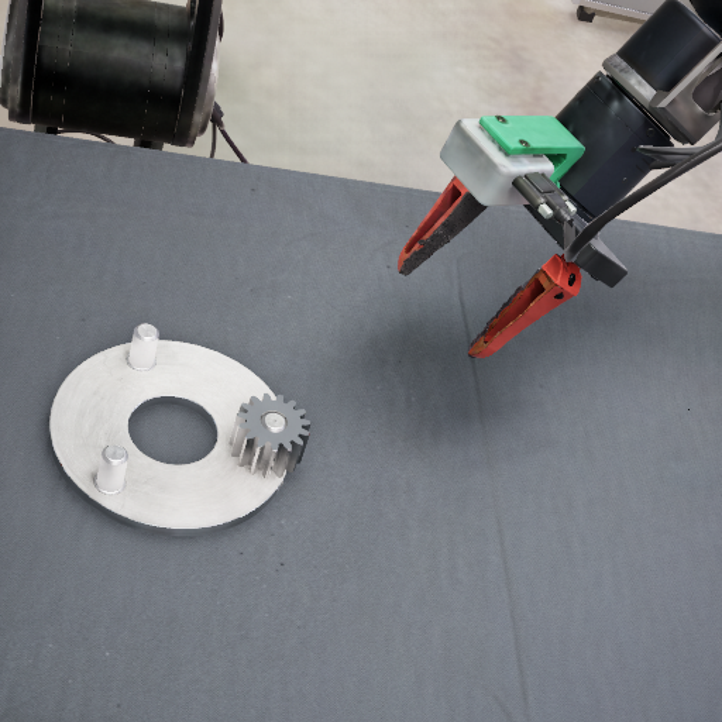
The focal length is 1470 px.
Which is further into the scene, the silver carrier at x=105, y=402 or pixel x=223, y=239?
Pixel x=223, y=239.
What is the distance between the camera and the gear at x=255, y=447?
81.5 centimeters or so.
How far away from the viewer does pixel x=422, y=636 sit?
Approximately 78.6 centimeters.
43 centimeters — is pixel x=447, y=402 closer than that to the camera?
No
Which object has the greater depth, pixel x=106, y=216 or pixel x=243, y=602?
Pixel x=106, y=216 is further away.
